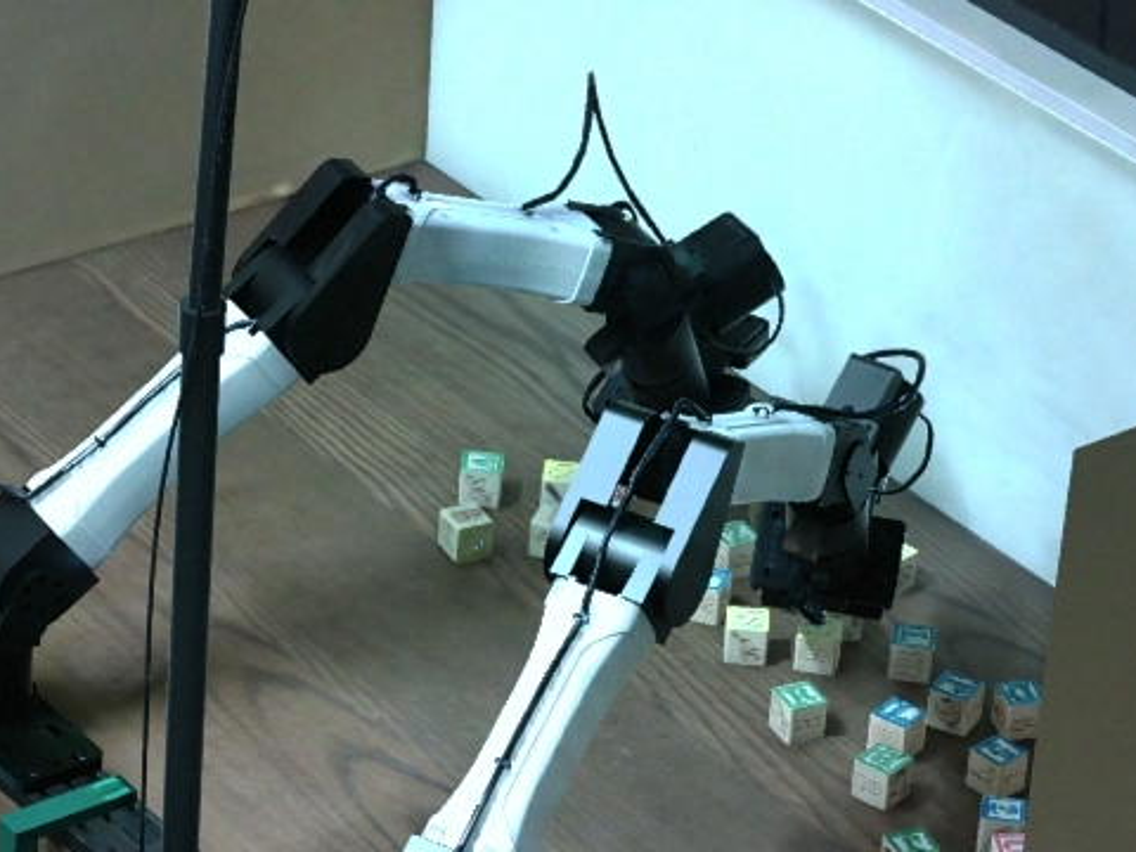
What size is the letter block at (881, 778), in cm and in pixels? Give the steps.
Actual span ≈ 4.3 cm
Endpoints: (877, 806), (886, 745)
Apparent span = √((886 − 877)² + (806 − 745)²) = 62 px
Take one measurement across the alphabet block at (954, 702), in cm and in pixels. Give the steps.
Actual span ≈ 4.0 cm
Endpoints: (945, 731), (963, 677)
Apparent span = √((963 − 945)² + (731 − 677)²) = 57 px
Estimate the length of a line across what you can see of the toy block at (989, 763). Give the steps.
Actual span ≈ 4.1 cm
Endpoints: (968, 761), (1026, 769)
Apparent span = √((1026 − 968)² + (769 − 761)²) = 59 px
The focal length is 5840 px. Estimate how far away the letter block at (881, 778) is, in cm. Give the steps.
Distance = focal length × actual span ÷ apparent span = 5840 × 4.3 ÷ 62 = 405.0 cm
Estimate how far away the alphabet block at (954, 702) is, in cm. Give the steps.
Distance = focal length × actual span ÷ apparent span = 5840 × 4.0 ÷ 57 = 409.8 cm
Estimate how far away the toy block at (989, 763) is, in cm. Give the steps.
Distance = focal length × actual span ÷ apparent span = 5840 × 4.1 ÷ 59 = 405.8 cm
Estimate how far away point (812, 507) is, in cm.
397.4
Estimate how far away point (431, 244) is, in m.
3.982
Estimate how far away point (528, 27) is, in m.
4.647
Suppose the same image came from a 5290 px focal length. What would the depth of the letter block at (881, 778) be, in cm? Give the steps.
Distance = focal length × actual span ÷ apparent span = 5290 × 4.3 ÷ 62 = 366.9 cm
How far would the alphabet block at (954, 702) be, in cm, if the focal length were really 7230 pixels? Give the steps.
Distance = focal length × actual span ÷ apparent span = 7230 × 4.0 ÷ 57 = 507.4 cm
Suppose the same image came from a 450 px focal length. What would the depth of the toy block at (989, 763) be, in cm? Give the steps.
Distance = focal length × actual span ÷ apparent span = 450 × 4.1 ÷ 59 = 31.3 cm
